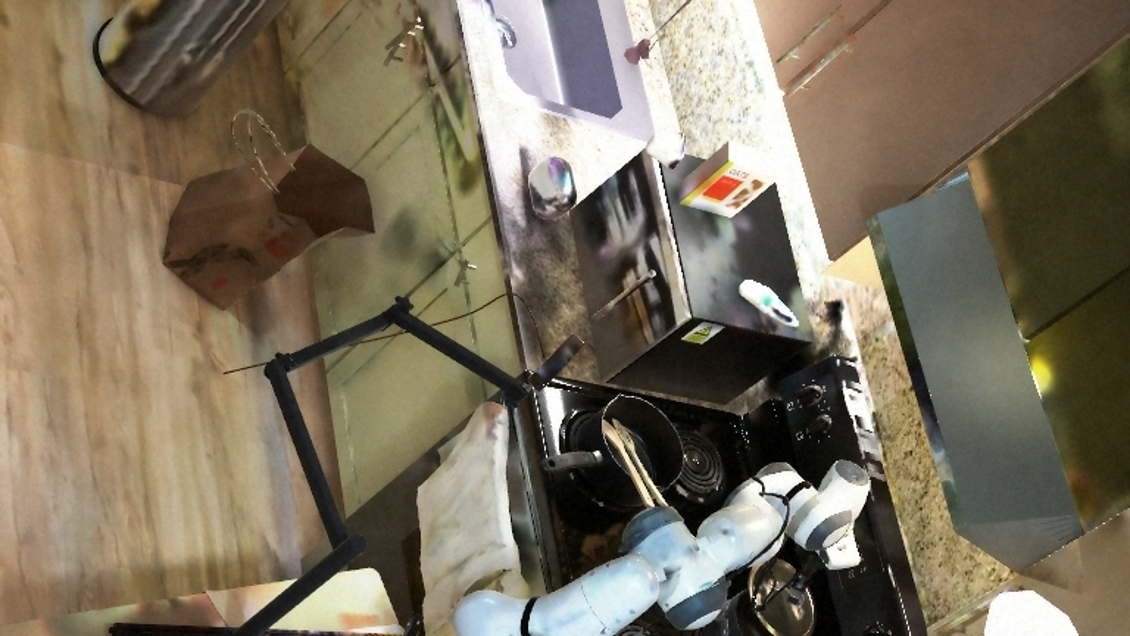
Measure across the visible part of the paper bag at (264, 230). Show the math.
Actual size ≈ 45.4 cm
Edges: (214, 304), (320, 150)
Apparent size = √((320 − 214)² + (304 − 150)²) = 187 px
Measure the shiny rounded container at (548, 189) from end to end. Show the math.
Actual size ≈ 13.2 cm
Edges: (546, 157), (558, 217)
Apparent size = √((558 − 546)² + (217 − 157)²) = 61 px
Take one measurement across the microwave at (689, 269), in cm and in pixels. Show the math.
Actual size ≈ 52.2 cm
Edges: (671, 169), (715, 403)
Apparent size = √((715 − 671)² + (403 − 169)²) = 238 px
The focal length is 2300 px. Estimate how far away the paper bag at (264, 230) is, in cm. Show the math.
Depth = focal length × actual size ÷ apparent size = 2300 × 45.4 ÷ 187 = 558.4 cm
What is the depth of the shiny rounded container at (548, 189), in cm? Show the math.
Depth = focal length × actual size ÷ apparent size = 2300 × 13.2 ÷ 61 = 497.7 cm
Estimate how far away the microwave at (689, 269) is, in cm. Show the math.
Depth = focal length × actual size ÷ apparent size = 2300 × 52.2 ÷ 238 = 504.5 cm
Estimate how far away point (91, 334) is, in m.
5.151
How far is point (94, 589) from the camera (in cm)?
480.9
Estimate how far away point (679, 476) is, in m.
4.531
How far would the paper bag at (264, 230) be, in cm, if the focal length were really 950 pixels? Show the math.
Depth = focal length × actual size ÷ apparent size = 950 × 45.4 ÷ 187 = 230.6 cm
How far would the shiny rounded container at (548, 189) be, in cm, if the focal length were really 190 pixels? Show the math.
Depth = focal length × actual size ÷ apparent size = 190 × 13.2 ÷ 61 = 41.1 cm
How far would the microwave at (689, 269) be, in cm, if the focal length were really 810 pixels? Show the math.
Depth = focal length × actual size ÷ apparent size = 810 × 52.2 ÷ 238 = 177.7 cm
